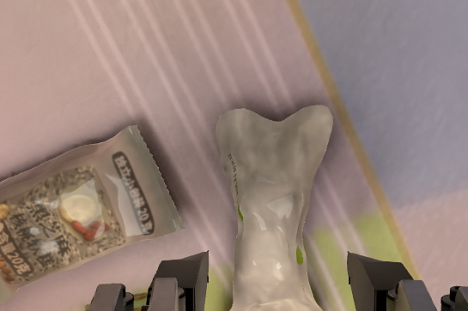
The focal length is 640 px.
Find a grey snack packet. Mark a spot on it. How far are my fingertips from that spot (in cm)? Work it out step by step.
Where the fingertips would meet: pixel (276, 256), depth ≈ 23.0 cm
Grey snack packet: pixel (72, 202), depth ≈ 23.0 cm
Forward = object depth − fingertip depth = 23.0 − 23.0 = 0.0 cm
Right of the fingertips ≈ -7.3 cm
Down from the fingertips ≈ -1.9 cm
Straight-line distance = √(forward² + right² + down²) = √(0.0² + (-7.3)² + (-1.9)²) = 7.5 cm
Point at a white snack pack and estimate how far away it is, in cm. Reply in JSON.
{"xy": [271, 195], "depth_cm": 22.8}
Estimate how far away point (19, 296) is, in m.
0.266
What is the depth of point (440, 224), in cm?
24.9
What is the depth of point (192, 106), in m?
0.238
